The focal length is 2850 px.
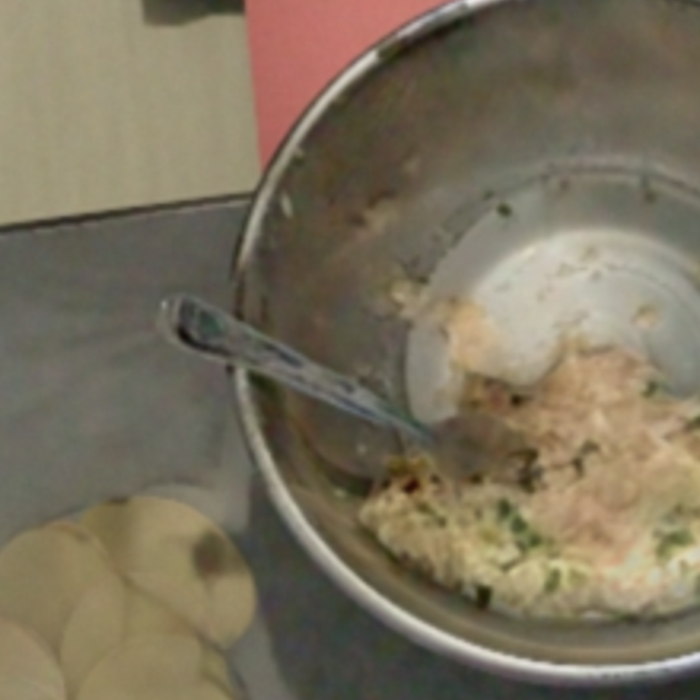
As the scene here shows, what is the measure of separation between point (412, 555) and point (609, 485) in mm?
77

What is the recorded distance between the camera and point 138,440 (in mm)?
1106

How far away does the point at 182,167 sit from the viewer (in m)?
1.986

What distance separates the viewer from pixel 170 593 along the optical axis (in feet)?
3.565

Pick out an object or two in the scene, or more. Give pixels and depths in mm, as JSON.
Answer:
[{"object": "steel filling bowl", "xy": [647, 160], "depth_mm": 1105}, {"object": "metal utensil", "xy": [447, 443], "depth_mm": 1063}]

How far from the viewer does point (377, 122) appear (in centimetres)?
107.5

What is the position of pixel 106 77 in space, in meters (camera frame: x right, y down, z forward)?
(-0.172, -0.192, 2.009)

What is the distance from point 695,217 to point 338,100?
0.497ft

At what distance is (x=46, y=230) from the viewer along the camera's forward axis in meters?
1.133

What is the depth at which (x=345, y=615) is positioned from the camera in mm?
1081

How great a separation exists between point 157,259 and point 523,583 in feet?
0.657

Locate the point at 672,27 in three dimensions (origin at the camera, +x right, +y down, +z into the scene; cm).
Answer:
(12.1, -12.1, 106.4)

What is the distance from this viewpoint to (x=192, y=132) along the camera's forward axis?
1992 mm

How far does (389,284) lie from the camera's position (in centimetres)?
110.1

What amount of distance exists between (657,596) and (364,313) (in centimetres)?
15.7
